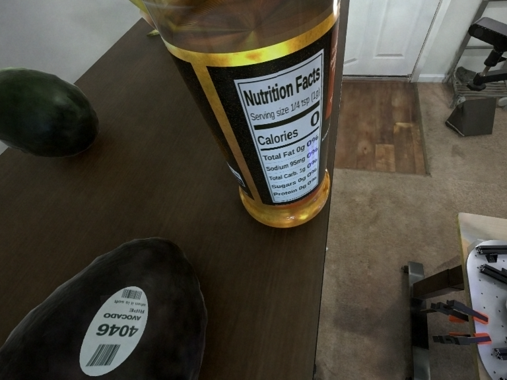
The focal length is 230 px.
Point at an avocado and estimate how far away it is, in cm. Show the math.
Location: (59, 128)
Edge pixels: (24, 153), (47, 72)
Span in pixels = √((47 − 24)² + (153 − 72)²) = 84 px
Physical span ≈ 6.1 cm
Distance from the camera = focal length × physical span ÷ span in pixels = 230 × 6.1 ÷ 84 = 16.7 cm
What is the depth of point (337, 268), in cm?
148.1
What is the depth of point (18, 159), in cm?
20.2
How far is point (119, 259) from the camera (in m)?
0.087
